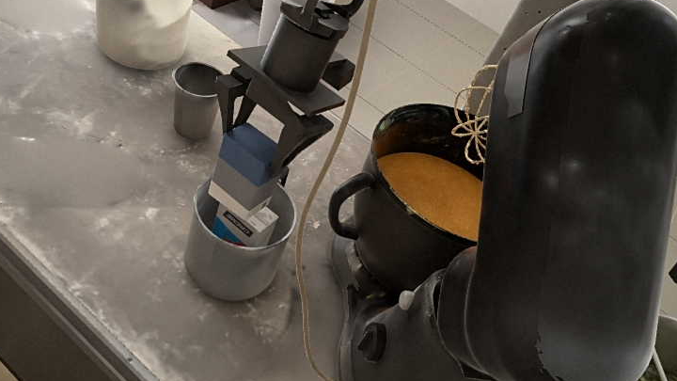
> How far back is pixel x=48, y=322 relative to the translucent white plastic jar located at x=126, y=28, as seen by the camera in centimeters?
16.4 cm
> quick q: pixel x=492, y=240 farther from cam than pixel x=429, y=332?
no
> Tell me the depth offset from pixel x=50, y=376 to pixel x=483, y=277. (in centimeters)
-53.7 cm
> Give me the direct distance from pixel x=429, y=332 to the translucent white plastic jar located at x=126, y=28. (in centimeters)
66.7 cm
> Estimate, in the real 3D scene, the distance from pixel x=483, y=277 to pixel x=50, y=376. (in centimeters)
86.7 cm
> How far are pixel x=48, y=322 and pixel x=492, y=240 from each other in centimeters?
92.3 cm
